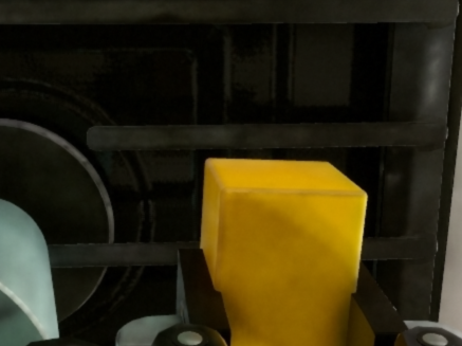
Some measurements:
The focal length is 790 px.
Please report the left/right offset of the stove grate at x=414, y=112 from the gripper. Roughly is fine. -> 9 cm right.
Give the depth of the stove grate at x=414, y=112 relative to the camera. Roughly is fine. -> 33 cm.
